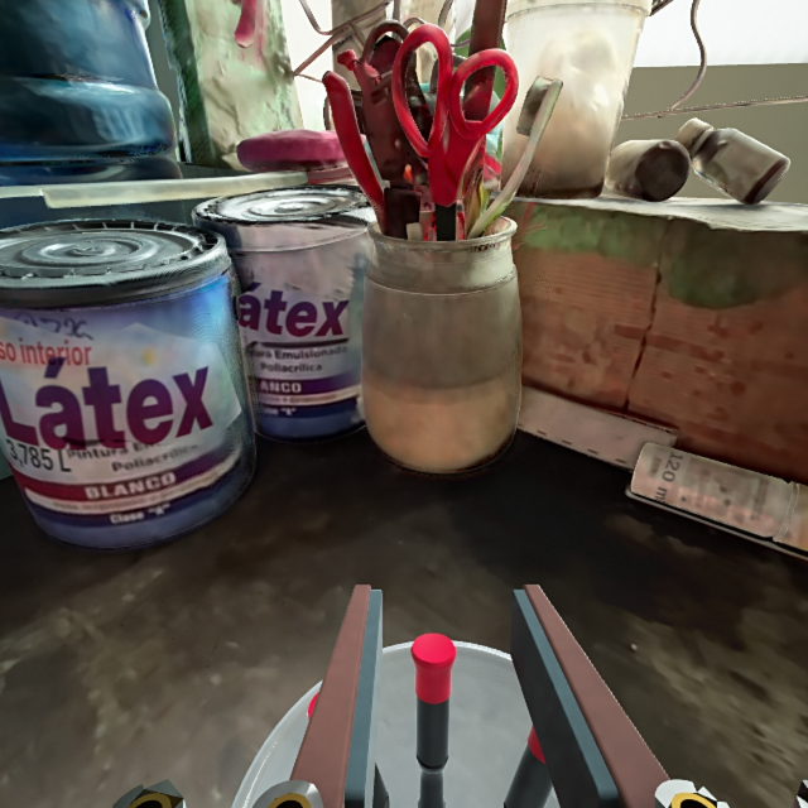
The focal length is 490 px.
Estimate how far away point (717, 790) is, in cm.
22.7
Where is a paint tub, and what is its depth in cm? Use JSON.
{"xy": [157, 457], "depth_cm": 32.8}
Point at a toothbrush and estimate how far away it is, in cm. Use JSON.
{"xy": [532, 114], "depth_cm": 31.7}
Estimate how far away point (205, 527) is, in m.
0.38
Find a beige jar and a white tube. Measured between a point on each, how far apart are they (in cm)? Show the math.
Beige jar: pixel (442, 398), depth ≈ 36.9 cm
White tube: pixel (662, 471), depth ≈ 37.2 cm
Difference across the image ≈ 17.4 cm
Depth difference = 37.2 − 36.9 = 0.3 cm
Total distance = √(difference across the image² + depth difference²) = √(17.4² + 0.3²) = 17.4 cm
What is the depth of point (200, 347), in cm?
32.3
